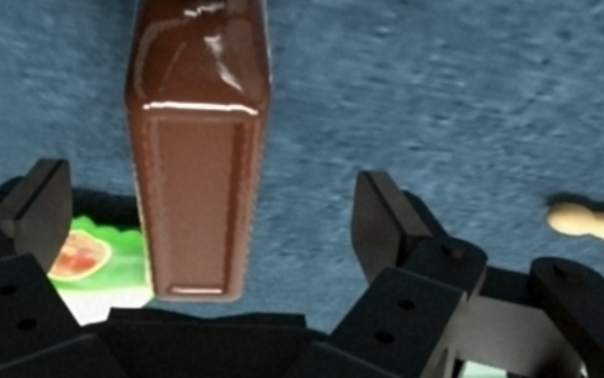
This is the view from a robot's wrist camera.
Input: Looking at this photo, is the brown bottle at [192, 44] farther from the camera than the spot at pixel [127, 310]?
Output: yes
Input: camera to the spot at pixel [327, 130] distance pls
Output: roughly 24.4 cm
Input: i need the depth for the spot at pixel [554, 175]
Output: roughly 28.7 cm
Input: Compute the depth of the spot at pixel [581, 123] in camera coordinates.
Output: roughly 25.6 cm
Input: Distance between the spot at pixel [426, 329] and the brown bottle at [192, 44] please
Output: roughly 8.3 cm
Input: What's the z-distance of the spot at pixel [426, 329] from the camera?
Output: roughly 8.4 cm
